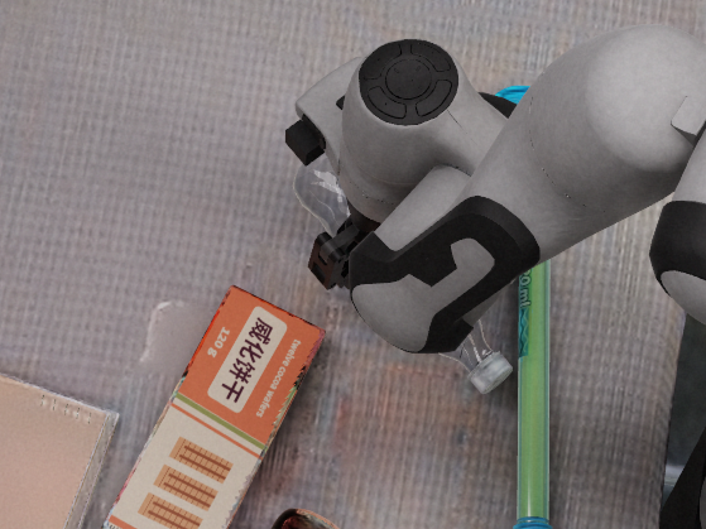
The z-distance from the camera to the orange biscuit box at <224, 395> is 2.3 metres.
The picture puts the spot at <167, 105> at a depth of 2.5 metres.
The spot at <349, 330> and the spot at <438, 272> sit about 0.4 metres from each other.
